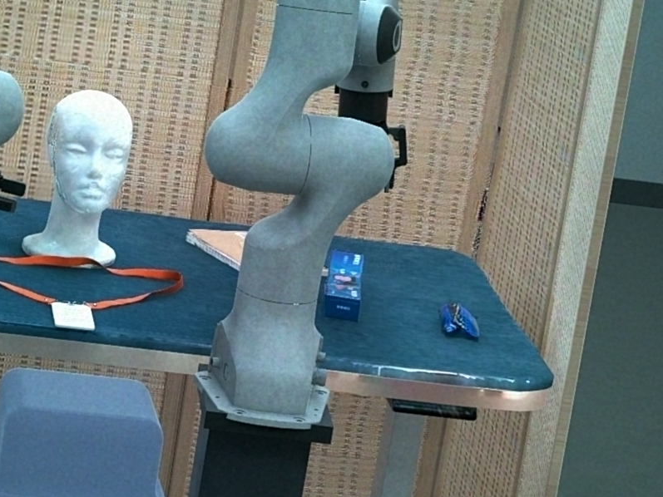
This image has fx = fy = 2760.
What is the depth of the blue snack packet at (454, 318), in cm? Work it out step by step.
Real size ≈ 6.0 cm
Edges: (438, 316), (476, 321)
Apparent size = √((476 − 438)² + (321 − 316)²) = 38 px
Distance from the camera = focal length × real size / apparent size = 2760 × 6.0 / 38 = 435.8 cm
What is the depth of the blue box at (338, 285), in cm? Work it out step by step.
Real size ≈ 5.7 cm
Edges: (324, 284), (360, 287)
Apparent size = √((360 − 324)² + (287 − 284)²) = 36 px
Distance from the camera = focal length × real size / apparent size = 2760 × 5.7 / 36 = 437.0 cm
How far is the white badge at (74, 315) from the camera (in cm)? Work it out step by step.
Real size ≈ 5.8 cm
Edges: (53, 314), (92, 316)
Apparent size = √((92 − 53)² + (316 − 314)²) = 39 px
Distance from the camera = focal length × real size / apparent size = 2760 × 5.8 / 39 = 410.5 cm
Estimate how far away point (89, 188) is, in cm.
418.5
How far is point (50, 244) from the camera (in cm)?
428.7
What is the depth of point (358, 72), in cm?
415.4
